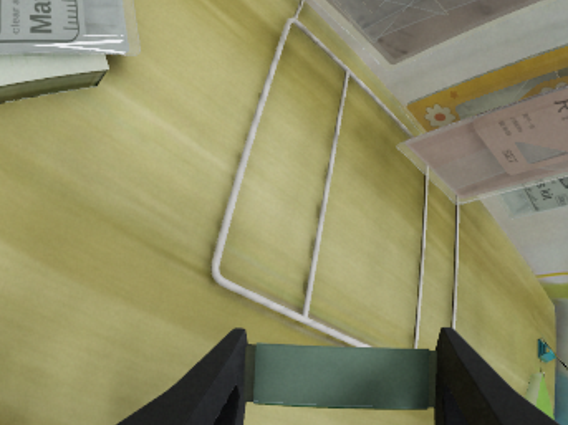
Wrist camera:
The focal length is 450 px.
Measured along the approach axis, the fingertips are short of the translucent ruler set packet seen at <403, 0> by 19.0 centimetres.
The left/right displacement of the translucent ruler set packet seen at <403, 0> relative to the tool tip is 3.1 centimetres to the right.
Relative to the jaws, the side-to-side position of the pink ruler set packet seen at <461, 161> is 7.3 centimetres to the right.
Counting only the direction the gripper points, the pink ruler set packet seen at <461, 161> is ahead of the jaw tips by 18.1 centimetres.
